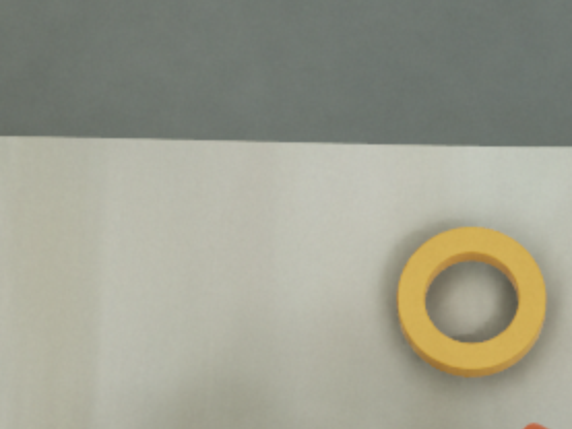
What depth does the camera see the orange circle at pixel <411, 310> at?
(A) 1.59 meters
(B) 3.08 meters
A
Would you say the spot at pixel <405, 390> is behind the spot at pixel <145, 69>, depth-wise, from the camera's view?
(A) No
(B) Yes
A
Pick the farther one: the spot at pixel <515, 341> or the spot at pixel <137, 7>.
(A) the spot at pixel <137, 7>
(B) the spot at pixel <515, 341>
A
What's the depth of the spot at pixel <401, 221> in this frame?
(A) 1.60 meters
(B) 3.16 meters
A
